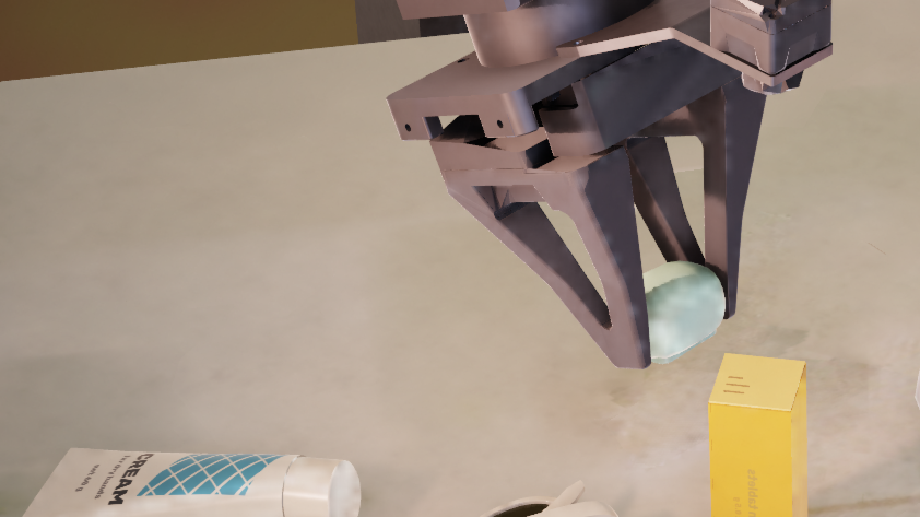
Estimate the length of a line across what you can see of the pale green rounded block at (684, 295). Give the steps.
Real span ≈ 2.7 cm
Endpoints: (681, 261), (690, 349)
Apparent span = √((690 − 681)² + (349 − 261)²) = 88 px
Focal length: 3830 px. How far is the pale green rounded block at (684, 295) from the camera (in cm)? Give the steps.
Depth = focal length × real span ÷ apparent span = 3830 × 2.7 ÷ 88 = 117.5 cm
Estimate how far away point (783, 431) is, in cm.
127.4
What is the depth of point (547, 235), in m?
1.149
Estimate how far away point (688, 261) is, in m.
1.170
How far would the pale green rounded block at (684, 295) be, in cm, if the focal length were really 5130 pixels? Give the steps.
Depth = focal length × real span ÷ apparent span = 5130 × 2.7 ÷ 88 = 157.4 cm
